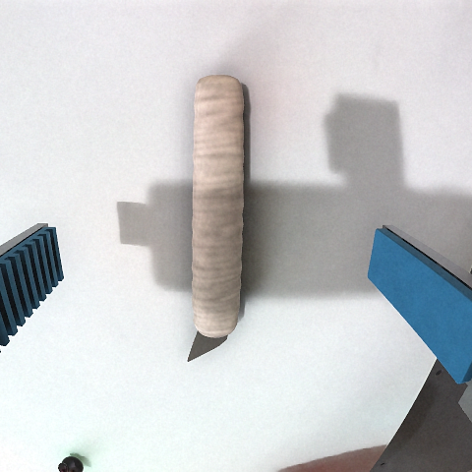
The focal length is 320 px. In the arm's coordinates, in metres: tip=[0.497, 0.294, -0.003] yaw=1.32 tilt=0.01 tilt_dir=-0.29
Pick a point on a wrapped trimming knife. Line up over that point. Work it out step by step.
Wrapped trimming knife: at (222, 275)
Where the gripper would land: (215, 226)
Offset right in the image ≈ 0.003 m
Offset up in the image ≈ -0.019 m
Image right, in the arm's axes = (cos(yaw), sin(yaw)) = (cos(1.32), sin(1.32)) = (0.248, 0.969)
Image up, in the arm's axes = (-sin(yaw), cos(yaw)) = (-0.969, 0.248)
Move = offset right × image right + offset up × image up = 0.003 × (0.248, 0.969) + (-0.019) × (-0.969, 0.248) = (0.019, -0.002) m
Target = tip + move = (0.497, 0.294) + (0.019, -0.002) = (0.516, 0.292) m
Length of the move = √(0.019² + (-0.002)²) = 0.019 m
Lined up already (within 0.02 m)? 0.019 < 0.02, so yes
